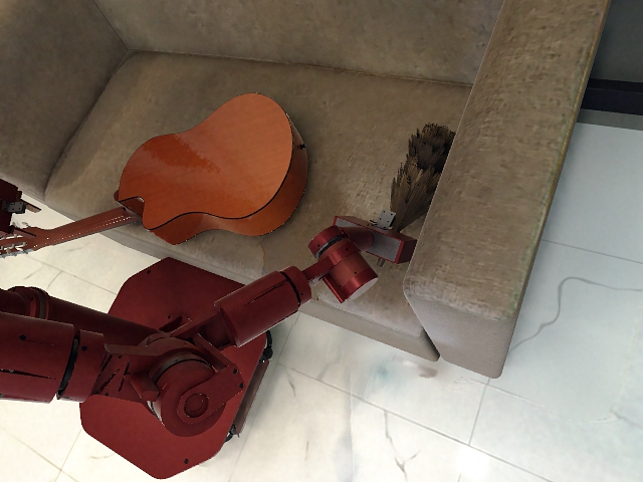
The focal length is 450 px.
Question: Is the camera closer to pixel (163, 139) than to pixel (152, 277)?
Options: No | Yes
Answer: Yes

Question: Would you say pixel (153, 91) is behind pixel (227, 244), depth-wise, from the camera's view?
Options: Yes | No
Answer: Yes

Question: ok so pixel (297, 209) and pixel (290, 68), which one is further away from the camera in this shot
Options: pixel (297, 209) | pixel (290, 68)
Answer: pixel (290, 68)

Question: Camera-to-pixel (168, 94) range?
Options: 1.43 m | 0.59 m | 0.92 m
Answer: 1.43 m

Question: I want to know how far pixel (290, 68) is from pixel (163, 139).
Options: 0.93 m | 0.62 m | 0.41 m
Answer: 0.41 m

